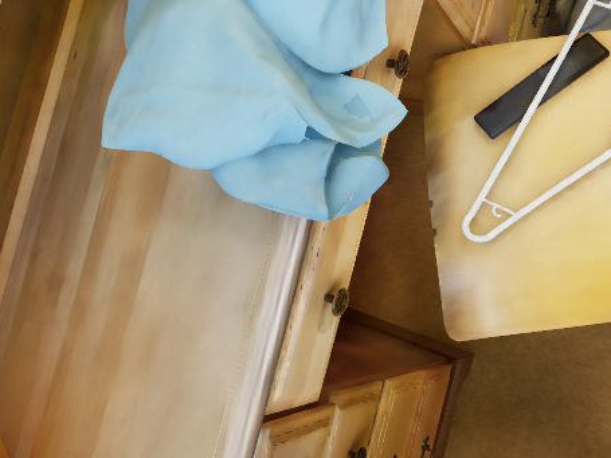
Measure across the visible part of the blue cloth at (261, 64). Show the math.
True size ~ 24.6 cm
Endpoints: (124, 42), (378, 84)
Size in pixels = sqrt((378 - 124)**2 + (84 - 42)**2) = 257 px
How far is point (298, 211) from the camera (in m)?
0.464
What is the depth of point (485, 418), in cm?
112.9
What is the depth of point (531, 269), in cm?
70.5
